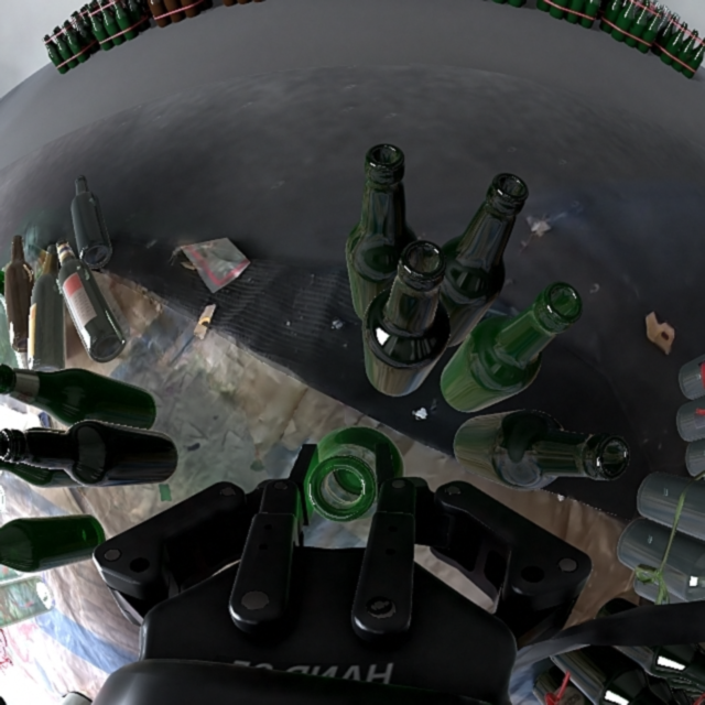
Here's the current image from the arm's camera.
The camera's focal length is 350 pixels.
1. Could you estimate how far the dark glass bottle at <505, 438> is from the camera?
The camera is 249 mm from the dark glass bottle at <505, 438>.
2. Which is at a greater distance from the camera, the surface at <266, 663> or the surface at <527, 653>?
My answer is the surface at <527, 653>.
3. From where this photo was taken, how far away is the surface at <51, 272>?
About 455 mm.
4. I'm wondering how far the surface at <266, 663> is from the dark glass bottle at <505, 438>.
Approximately 245 mm.
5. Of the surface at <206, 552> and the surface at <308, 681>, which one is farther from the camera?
It would be the surface at <206, 552>.
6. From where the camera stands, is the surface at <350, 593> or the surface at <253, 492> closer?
The surface at <350, 593> is the nearer one.
